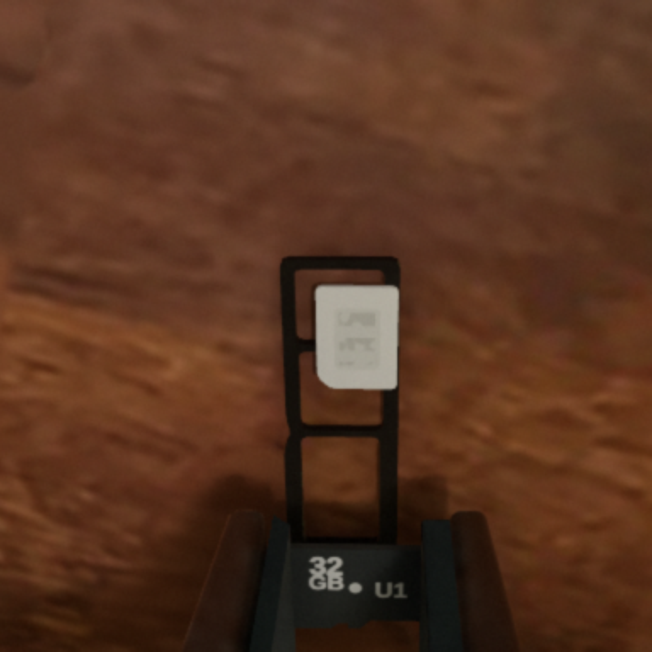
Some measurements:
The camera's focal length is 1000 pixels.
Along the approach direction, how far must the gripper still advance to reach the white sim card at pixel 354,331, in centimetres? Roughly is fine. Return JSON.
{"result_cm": 1}
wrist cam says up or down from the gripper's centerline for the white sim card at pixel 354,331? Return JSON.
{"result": "up"}
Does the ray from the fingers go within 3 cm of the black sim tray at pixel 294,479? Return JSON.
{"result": true}
